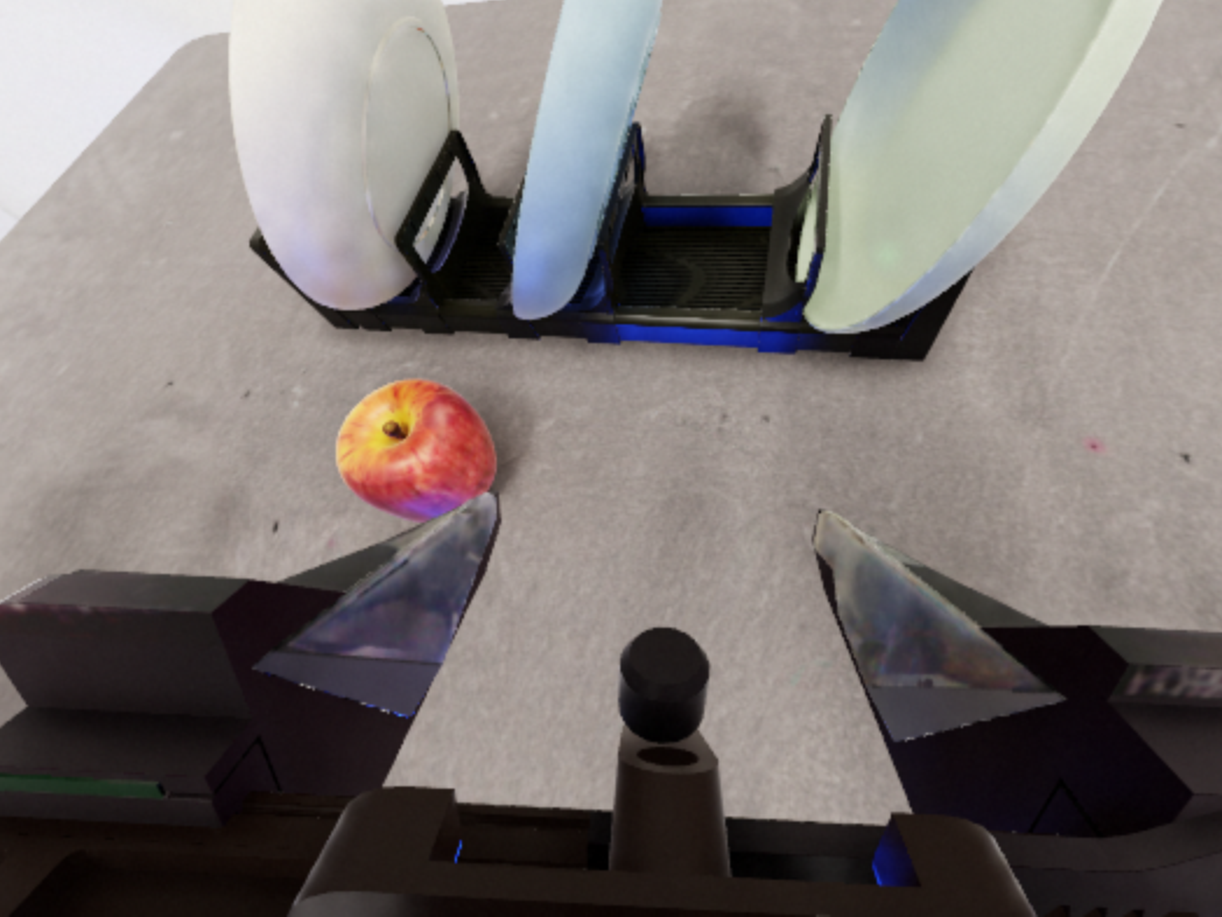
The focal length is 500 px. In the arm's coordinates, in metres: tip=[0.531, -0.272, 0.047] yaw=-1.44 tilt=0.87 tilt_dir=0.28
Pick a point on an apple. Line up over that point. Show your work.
Apple: at (397, 467)
Going straight down, the gripper lands at: (690, 593)
Gap right in the picture ≈ -0.131 m
Gap up in the picture ≈ 0.044 m
Picture right, in the arm's axes = (cos(yaw), sin(yaw)) = (cos(-1.44), sin(-1.44)) = (0.130, -0.991)
Picture up, in the arm's axes = (-sin(yaw), cos(yaw)) = (0.991, 0.130)
Move = gap right × picture right + gap up × picture up = -0.131 × (0.130, -0.991) + 0.044 × (0.991, 0.130) = (0.027, 0.136) m
New position = tip + move = (0.531, -0.272) + (0.027, 0.136) = (0.558, -0.136) m
Length of the move = √(0.027² + 0.136²) = 0.139 m
Lined up before moving (within 0.02 m)? 0.139 ≥ 0.02, so no
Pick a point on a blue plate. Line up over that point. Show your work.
Blue plate: at (579, 134)
Going straight down, the gripper lands at: (690, 593)
Gap right in the picture ≈ -0.030 m
Gap up in the picture ≈ 0.135 m
Picture right, in the arm's axes = (cos(yaw), sin(yaw)) = (cos(-1.44), sin(-1.44)) = (0.130, -0.991)
Picture up, in the arm's axes = (-sin(yaw), cos(yaw)) = (0.991, 0.130)
Move = gap right × picture right + gap up × picture up = -0.030 × (0.130, -0.991) + 0.135 × (0.991, 0.130) = (0.130, 0.047) m
New position = tip + move = (0.531, -0.272) + (0.130, 0.047) = (0.661, -0.225) m
Length of the move = √(0.130² + 0.047²) = 0.138 m
Lined up before moving (within 0.02 m)? 0.138 ≥ 0.02, so no
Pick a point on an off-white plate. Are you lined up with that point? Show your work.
Off-white plate: at (367, 59)
Going straight down, the gripper lands at: (690, 593)
Gap right in the picture ≈ -0.134 m
Gap up in the picture ≈ 0.203 m
Picture right, in the arm's axes = (cos(yaw), sin(yaw)) = (cos(-1.44), sin(-1.44)) = (0.130, -0.991)
Picture up, in the arm's axes = (-sin(yaw), cos(yaw)) = (0.991, 0.130)
Move = gap right × picture right + gap up × picture up = -0.134 × (0.130, -0.991) + 0.203 × (0.991, 0.130) = (0.184, 0.159) m
New position = tip + move = (0.531, -0.272) + (0.184, 0.159) = (0.715, -0.113) m
Length of the move = √(0.184² + 0.159²) = 0.243 m
Lined up (within 0.02 m)? 0.243 ≥ 0.02, so no
